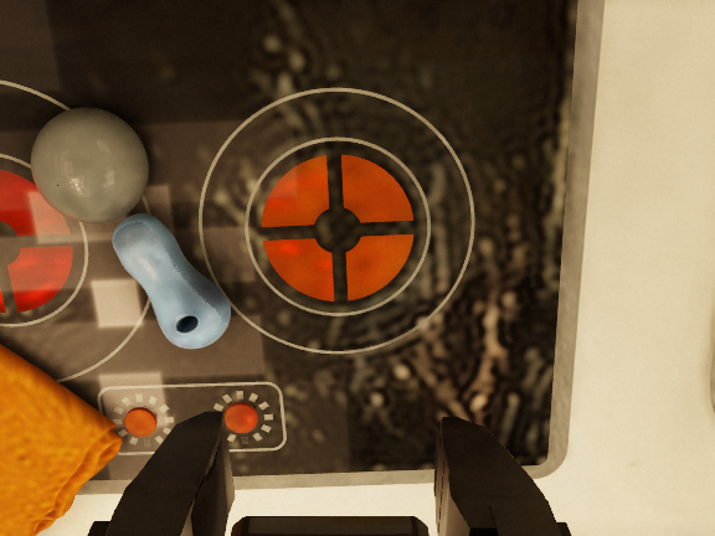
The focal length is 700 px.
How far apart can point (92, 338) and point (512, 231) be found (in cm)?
14.7

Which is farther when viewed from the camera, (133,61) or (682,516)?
(682,516)

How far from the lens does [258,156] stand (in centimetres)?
21.8

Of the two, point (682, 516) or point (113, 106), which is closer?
point (113, 106)

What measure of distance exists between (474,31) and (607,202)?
0.07 meters

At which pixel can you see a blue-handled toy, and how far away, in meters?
(81,156), 0.200 meters

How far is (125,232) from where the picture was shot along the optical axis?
0.21 m

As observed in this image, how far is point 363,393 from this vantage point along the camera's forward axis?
248 mm

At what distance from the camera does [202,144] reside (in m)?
0.22

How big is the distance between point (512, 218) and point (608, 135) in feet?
0.13

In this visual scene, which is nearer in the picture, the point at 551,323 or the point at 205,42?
the point at 205,42

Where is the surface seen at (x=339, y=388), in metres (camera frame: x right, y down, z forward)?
(-0.006, 0.043, 0.247)

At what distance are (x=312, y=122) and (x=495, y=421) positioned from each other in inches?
4.90

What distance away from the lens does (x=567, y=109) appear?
0.21 metres

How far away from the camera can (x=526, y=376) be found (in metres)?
0.25

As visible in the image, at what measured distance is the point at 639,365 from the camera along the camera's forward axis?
0.822 ft

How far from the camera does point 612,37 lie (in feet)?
0.70

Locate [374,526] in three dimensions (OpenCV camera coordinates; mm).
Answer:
(2, 36, 98)
